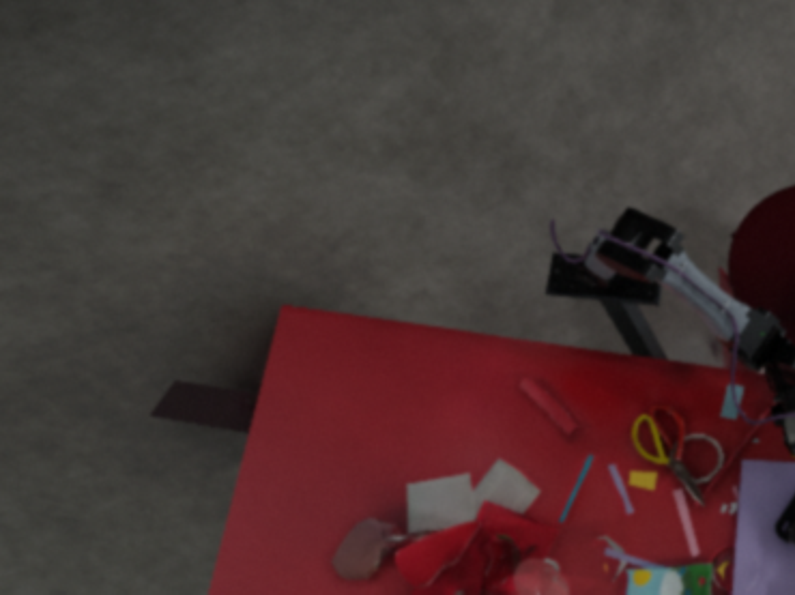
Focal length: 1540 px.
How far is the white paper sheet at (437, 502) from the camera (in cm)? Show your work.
Real span ≈ 11.8 cm
Edges: (408, 507), (472, 498)
Span in pixels = sqrt((472 - 408)^2 + (507 - 498)^2) = 65 px
Depth = focal length * real span / span in pixels = 1540 * 11.8 / 65 = 279.6 cm
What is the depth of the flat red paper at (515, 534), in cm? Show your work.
Real span ≈ 14.0 cm
Edges: (477, 515), (547, 550)
Span in pixels = sqrt((547 - 477)^2 + (550 - 515)^2) = 78 px
Depth = focal length * real span / span in pixels = 1540 * 14.0 / 78 = 276.4 cm
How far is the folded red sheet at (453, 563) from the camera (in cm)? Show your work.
Real span ≈ 19.5 cm
Edges: (406, 581), (513, 542)
Span in pixels = sqrt((513 - 406)^2 + (581 - 542)^2) = 114 px
Depth = focal length * real span / span in pixels = 1540 * 19.5 / 114 = 263.4 cm
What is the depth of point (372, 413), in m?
2.845
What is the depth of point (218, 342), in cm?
382.7
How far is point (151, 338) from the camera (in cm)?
388.6
